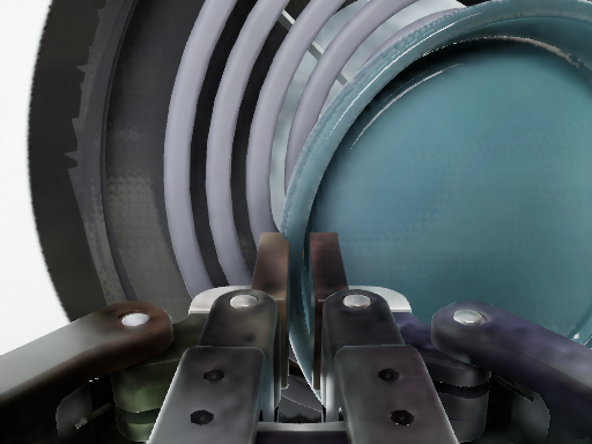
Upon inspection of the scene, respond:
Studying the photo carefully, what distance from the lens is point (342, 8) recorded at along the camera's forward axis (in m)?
0.220

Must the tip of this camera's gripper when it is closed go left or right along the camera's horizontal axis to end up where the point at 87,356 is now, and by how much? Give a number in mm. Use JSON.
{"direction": "left", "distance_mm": 33}

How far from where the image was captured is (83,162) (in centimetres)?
18.0

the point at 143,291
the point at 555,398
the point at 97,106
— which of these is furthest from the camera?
the point at 143,291

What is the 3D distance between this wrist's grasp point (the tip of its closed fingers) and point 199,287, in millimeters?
49

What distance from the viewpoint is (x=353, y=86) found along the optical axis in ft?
0.478

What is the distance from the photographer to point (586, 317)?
0.203 m

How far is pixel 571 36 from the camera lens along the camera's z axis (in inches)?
6.52

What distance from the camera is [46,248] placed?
184mm

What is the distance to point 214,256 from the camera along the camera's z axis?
21.8cm

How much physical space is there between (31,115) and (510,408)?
0.453 feet

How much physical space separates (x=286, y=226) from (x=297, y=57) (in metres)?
0.059

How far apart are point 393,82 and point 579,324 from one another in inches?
4.00

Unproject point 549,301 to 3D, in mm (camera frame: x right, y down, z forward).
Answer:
(78, 24, 197)

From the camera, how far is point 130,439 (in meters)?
0.113

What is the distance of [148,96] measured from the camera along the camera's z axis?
192mm

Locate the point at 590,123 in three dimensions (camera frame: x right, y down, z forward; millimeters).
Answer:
(83, -28, 182)

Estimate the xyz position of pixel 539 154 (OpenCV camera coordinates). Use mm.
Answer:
(69, -19, 181)

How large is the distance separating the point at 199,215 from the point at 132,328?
108 millimetres

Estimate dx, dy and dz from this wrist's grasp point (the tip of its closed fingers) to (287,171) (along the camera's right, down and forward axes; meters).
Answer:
(-0.003, -0.027, 0.036)

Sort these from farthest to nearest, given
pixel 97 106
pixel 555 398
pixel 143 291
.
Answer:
1. pixel 143 291
2. pixel 97 106
3. pixel 555 398

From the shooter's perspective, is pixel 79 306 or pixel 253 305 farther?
pixel 79 306

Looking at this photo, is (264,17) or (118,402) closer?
(118,402)

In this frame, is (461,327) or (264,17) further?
(264,17)

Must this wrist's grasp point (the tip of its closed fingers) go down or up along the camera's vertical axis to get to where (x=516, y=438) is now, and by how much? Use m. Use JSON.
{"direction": "down", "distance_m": 0.026}

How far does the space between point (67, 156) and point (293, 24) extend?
73mm

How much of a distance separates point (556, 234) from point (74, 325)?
0.142 meters
